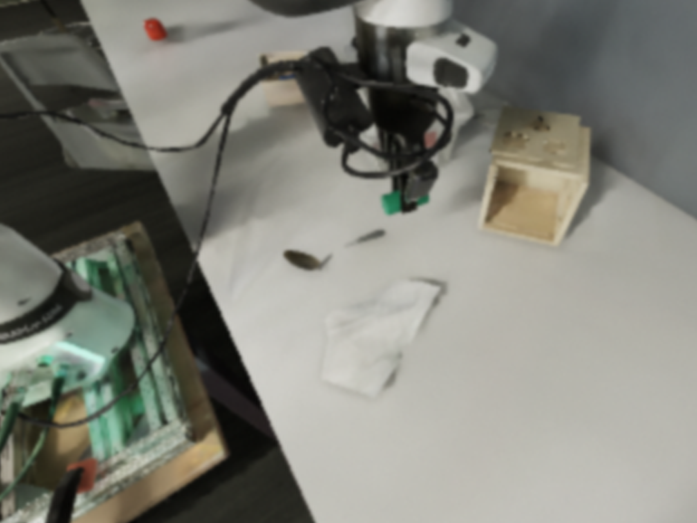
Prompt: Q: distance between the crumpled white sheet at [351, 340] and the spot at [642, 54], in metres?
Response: 0.660 m.

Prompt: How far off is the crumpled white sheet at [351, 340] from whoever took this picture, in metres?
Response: 0.516 m.

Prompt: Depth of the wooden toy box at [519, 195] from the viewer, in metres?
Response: 0.624 m.

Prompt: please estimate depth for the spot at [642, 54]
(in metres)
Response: 0.509 m.

